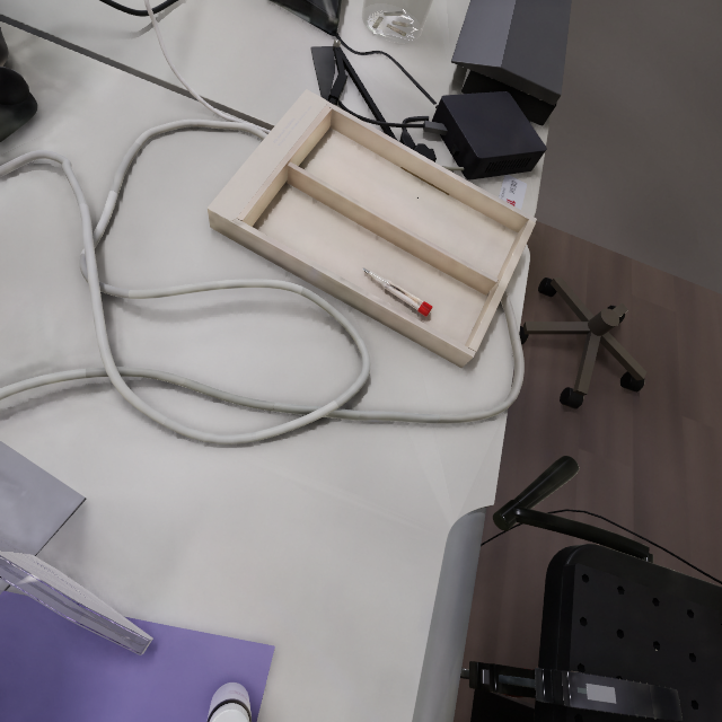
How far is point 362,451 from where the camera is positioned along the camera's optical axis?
40.5 cm

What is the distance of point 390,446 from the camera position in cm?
41.3

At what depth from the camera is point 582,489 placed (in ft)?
4.103

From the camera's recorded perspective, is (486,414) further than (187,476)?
Yes

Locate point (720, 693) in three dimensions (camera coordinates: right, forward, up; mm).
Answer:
(262, 351, -243)

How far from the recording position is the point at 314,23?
636mm

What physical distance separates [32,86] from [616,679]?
0.720 m

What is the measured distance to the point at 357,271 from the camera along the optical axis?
0.477 m

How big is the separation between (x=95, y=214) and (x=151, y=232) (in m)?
0.052

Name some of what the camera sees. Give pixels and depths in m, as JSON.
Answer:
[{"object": "wooden tray", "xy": [345, 197], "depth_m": 0.473}, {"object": "black folding stand", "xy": [323, 67], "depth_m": 0.606}, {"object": "cable", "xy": [510, 399], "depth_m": 0.448}, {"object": "small dark computer", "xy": [494, 141], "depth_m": 0.570}]

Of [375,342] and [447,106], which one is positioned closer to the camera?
[375,342]

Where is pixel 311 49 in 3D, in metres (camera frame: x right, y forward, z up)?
(-0.063, 0.616, 0.399)

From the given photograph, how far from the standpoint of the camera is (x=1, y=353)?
0.372 meters

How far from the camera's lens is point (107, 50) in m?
0.537

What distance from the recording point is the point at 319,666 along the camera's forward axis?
1.088 feet

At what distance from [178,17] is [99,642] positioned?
66.4cm

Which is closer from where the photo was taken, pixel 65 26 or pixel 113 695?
pixel 113 695

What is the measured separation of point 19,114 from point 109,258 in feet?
0.592
